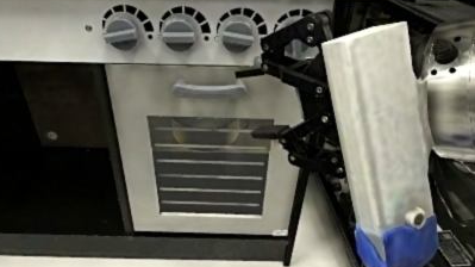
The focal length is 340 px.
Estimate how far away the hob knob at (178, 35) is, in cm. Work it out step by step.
Actual size ≈ 4.2 cm
Endpoints: (173, 51), (184, 18)
Size in the image = √((184 - 173)² + (51 - 18)²) = 35 px
Distance from the camera = focal length · actual size / size in the image = 340 · 4.2 / 35 = 40.8 cm
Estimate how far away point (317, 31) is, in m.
0.258
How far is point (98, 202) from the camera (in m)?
0.707
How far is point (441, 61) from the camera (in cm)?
18.8
